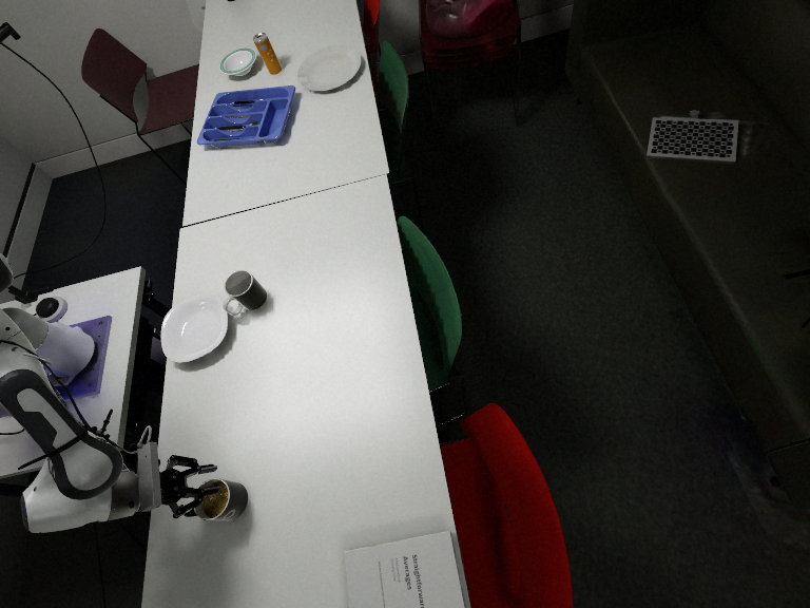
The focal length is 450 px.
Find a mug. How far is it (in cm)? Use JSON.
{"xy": [234, 501], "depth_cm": 103.5}
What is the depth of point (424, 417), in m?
1.10
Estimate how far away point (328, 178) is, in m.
1.54
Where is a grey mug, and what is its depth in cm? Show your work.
Pixel: (248, 293)
Opposite edges: (225, 310), (256, 279)
Apparent size = sqrt((256 - 225)**2 + (310 - 279)**2) = 44 px
Physical size ~ 12.4 cm
Distance = focal length * physical size / apparent size = 450 * 12.4 / 44 = 126.8 cm
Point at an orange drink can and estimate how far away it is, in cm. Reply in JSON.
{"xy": [265, 44], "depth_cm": 175.2}
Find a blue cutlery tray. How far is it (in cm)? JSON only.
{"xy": [269, 125], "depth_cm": 170.5}
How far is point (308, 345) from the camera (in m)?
1.26
